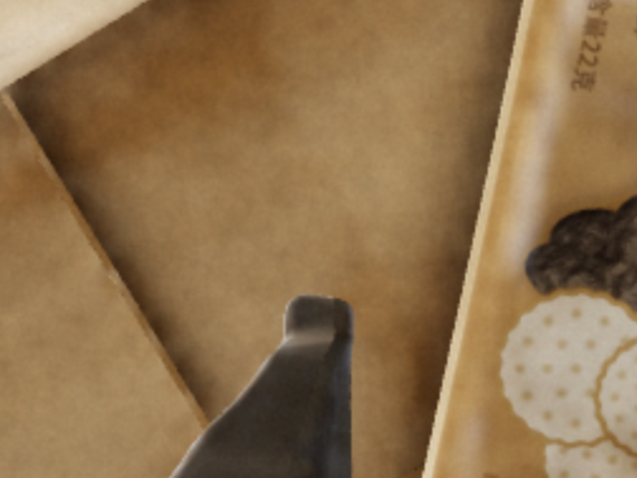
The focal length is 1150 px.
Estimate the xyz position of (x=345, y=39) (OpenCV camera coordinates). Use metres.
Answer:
(0.004, -0.029, 0.163)

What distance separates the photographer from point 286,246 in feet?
0.553

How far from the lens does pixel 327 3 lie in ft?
0.534

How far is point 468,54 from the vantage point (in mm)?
163

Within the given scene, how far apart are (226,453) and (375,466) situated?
8.9 cm

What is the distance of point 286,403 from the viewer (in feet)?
0.311

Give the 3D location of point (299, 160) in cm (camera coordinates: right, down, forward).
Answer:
(-0.3, -1.1, 16.7)

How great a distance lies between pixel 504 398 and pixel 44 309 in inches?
2.59

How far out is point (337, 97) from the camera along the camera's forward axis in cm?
16.5

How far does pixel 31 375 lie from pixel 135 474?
21mm

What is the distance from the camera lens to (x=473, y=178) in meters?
0.165

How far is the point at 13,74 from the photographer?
0.161 metres

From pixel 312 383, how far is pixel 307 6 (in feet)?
0.259

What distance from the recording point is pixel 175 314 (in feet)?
0.562

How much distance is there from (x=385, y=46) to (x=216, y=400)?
5.8 centimetres

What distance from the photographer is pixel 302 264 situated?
6.65 inches

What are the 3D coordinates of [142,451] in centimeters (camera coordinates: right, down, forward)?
(-2.5, 3.0, 16.8)
